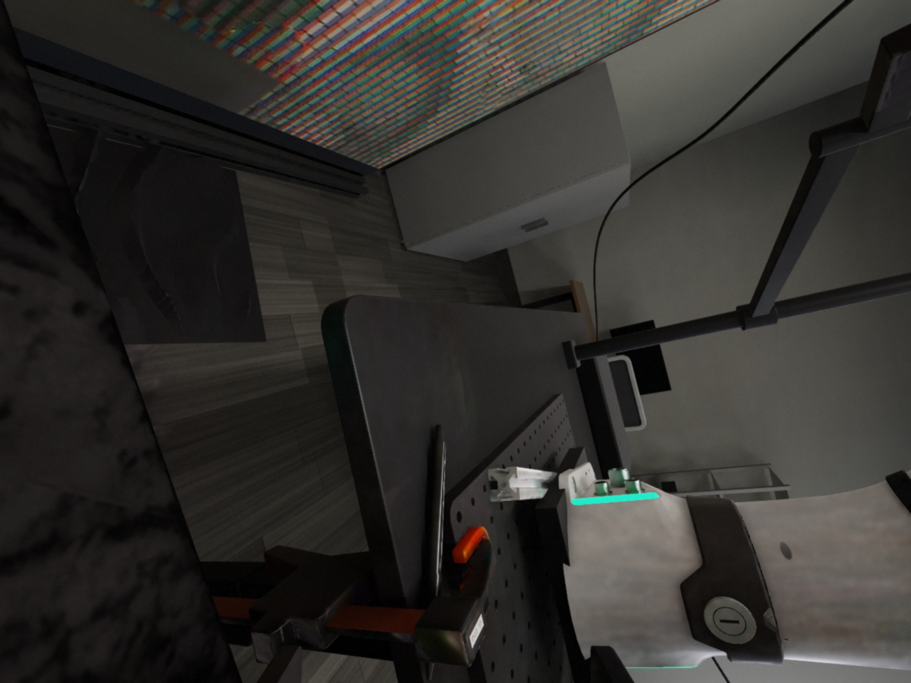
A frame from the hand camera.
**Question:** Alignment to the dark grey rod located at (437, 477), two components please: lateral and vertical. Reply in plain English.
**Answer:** The horizontal and vertical correction to target the dark grey rod located at (437, 477) is 1.0 cm left and 2.3 cm up.

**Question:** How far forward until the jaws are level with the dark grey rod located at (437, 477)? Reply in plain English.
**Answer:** The remaining forward travel before the fingers are even with the dark grey rod located at (437, 477) is 13.5 cm.

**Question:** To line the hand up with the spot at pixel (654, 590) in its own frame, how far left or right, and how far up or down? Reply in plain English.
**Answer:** To line the gripper up with the spot at pixel (654, 590) in its own frame, it should move 15.7 cm right and 7.4 cm down.

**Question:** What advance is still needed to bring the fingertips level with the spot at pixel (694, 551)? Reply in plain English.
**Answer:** In the gripper's forward direction, the gap from the tips to the spot at pixel (694, 551) measures 18.5 cm.

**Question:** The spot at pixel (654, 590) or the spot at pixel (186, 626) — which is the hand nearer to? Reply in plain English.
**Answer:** Out of the spot at pixel (654, 590) and the spot at pixel (186, 626), the TCP is closer to the spot at pixel (186, 626).

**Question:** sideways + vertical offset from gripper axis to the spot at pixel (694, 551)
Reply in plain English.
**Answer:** The sideways and vertical offset from the gripper's axis to the spot at pixel (694, 551) is 19.0 cm right and 4.4 cm down.

